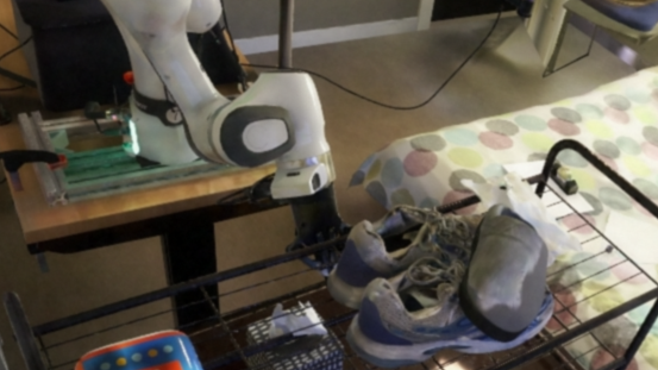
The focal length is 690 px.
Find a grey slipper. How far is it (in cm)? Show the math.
Location: (502, 239)
Opposite edges: (468, 263), (544, 285)
Size in pixels = √((544 - 468)² + (285 - 263)²) = 79 px
Real size ≈ 9.3 cm
Distance = focal length · real size / size in pixels = 690 · 9.3 / 79 = 81.2 cm
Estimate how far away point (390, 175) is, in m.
2.45
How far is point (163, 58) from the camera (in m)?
0.99
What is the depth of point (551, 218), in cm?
107.5
